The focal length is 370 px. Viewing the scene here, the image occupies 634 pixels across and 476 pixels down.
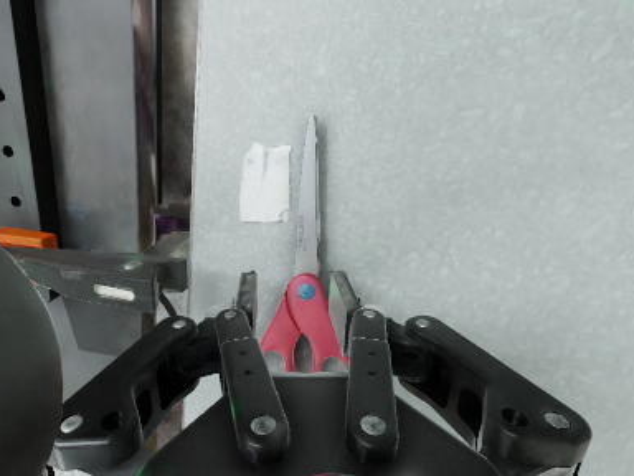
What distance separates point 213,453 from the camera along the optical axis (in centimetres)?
8.4

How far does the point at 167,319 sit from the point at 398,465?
0.088m

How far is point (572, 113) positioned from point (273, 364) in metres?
0.196

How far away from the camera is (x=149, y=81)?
176mm

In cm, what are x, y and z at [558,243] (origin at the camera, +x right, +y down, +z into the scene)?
(11.4, 0.3, 19.1)

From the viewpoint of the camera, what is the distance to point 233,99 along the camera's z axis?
0.570 feet

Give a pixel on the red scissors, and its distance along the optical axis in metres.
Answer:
(301, 293), 0.194 metres

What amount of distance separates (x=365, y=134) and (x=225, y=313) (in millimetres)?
104

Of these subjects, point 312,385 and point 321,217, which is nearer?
point 312,385

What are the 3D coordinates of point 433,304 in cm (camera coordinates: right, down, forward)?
(6.1, 3.6, 20.5)

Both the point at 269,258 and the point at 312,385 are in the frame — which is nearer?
the point at 312,385

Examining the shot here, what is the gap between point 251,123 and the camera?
177 millimetres

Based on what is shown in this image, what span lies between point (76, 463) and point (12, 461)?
93 mm

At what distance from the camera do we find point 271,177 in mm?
185

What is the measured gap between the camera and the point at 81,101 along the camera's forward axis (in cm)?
16.7

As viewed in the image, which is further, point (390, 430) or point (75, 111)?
point (75, 111)

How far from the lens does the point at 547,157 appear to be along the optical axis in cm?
17.8

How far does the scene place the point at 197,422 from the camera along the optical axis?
3.63 inches
